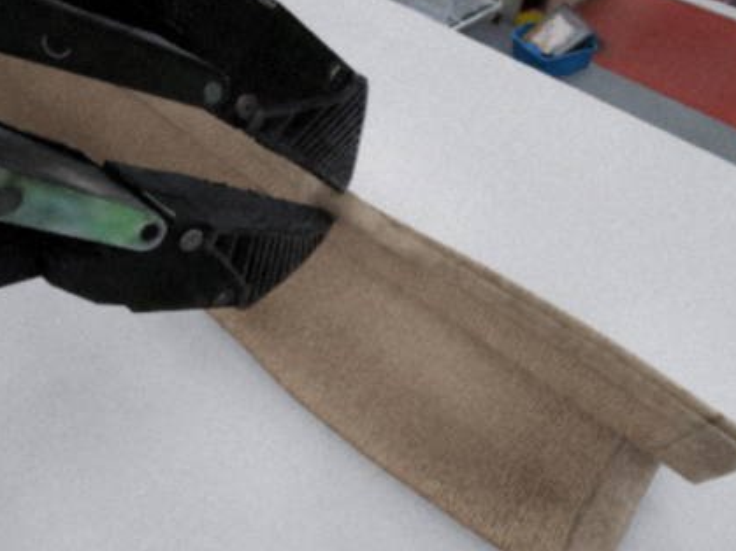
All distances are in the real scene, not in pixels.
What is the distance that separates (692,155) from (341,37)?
0.31m

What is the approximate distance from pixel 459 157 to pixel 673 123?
1.72 metres

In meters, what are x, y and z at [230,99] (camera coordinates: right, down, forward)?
(-0.026, -0.034, 0.089)

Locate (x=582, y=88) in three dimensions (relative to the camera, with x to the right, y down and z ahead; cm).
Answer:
(83.0, -72.4, 174.1)

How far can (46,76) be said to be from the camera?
369mm

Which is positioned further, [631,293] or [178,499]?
[631,293]

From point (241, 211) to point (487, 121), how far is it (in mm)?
282

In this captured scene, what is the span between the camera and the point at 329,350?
9.35 inches

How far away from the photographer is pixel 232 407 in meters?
0.23

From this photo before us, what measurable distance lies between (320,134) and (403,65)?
321mm

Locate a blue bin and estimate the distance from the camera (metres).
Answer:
(522, 55), 1.803 metres

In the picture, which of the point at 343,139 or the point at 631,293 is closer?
the point at 343,139

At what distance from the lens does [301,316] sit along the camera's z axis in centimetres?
24.8

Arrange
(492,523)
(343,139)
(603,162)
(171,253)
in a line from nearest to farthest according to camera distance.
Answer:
1. (171,253)
2. (343,139)
3. (492,523)
4. (603,162)

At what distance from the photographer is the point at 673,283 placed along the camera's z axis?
0.26m

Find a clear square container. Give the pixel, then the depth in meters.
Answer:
(584, 39), 1.719 meters

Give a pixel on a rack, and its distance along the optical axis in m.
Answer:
[450,7], 1.732 m

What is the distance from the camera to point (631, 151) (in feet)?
1.08

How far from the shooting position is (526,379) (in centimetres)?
21.7

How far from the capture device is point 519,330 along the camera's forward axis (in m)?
0.17
